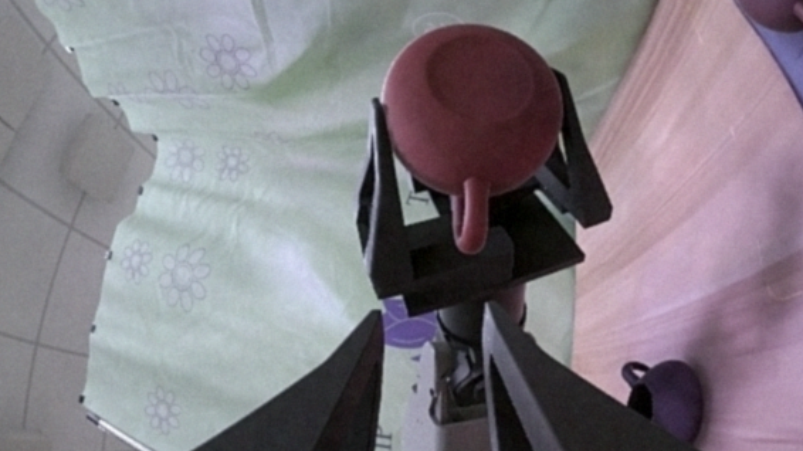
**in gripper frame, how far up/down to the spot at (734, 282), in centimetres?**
9.1 centimetres down.

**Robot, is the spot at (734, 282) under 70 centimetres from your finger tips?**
Yes.

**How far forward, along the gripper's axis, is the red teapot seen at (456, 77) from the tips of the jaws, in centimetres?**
7.5 centimetres.

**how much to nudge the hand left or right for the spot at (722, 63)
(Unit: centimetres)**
26.3 centimetres to the right.

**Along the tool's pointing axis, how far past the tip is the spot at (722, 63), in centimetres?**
21.8 centimetres.

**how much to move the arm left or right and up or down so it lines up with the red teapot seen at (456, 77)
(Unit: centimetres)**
0.9 centimetres to the right and 5.7 centimetres up.

